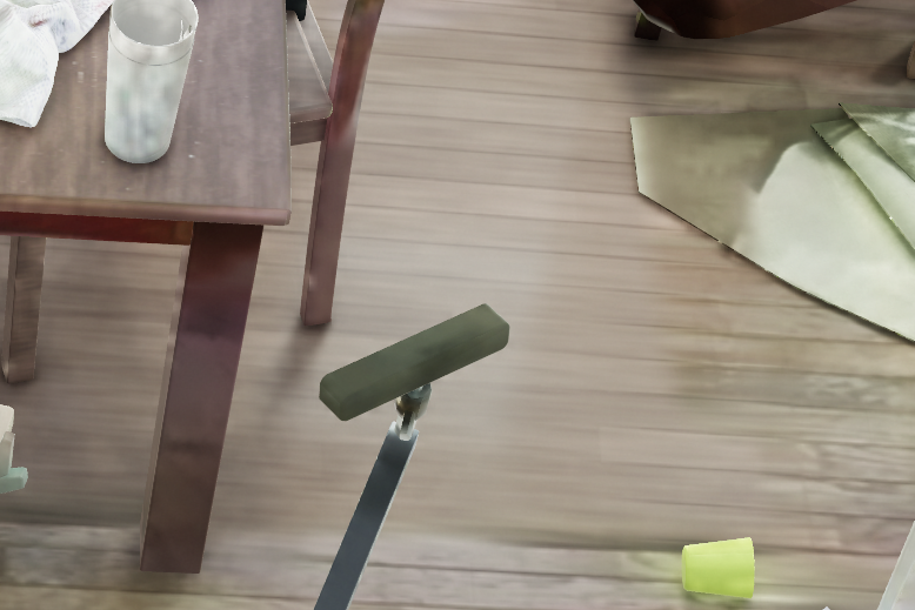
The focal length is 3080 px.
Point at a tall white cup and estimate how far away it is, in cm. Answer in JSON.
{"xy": [142, 20], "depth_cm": 321.1}
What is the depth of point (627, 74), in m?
4.480
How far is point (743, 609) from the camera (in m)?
3.914
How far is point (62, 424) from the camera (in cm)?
396.8
